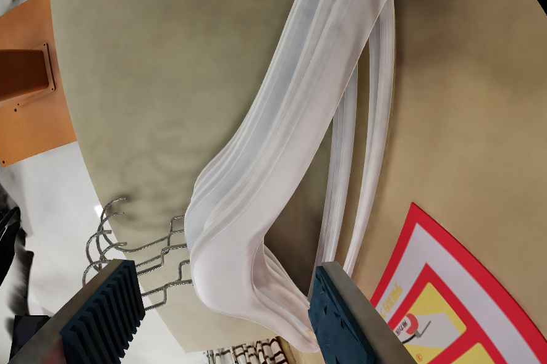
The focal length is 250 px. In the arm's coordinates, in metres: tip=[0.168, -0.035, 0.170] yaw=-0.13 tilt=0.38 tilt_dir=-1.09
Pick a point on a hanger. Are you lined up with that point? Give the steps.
Hanger: pixel (227, 236)
Going straight down, the gripper lands at: (194, 150)
Gap right in the picture ~ 0.014 m
Gap up in the picture ~ -0.030 m
Picture right, in the arm's axes = (cos(yaw), sin(yaw)) = (cos(-0.13), sin(-0.13)) = (0.992, -0.130)
Picture up, in the arm's axes = (-sin(yaw), cos(yaw)) = (0.130, 0.992)
Move = gap right * picture right + gap up * picture up = 0.014 * (0.992, -0.130) + (-0.030) * (0.130, 0.992) = (0.010, -0.032) m
Target = tip + move = (0.168, -0.035) + (0.010, -0.032) = (0.178, -0.067) m
Distance to move = sqrt(0.010**2 + (-0.032)**2) = 0.034 m
Lined up (within 0.02 m)? 0.034 >= 0.02, so no
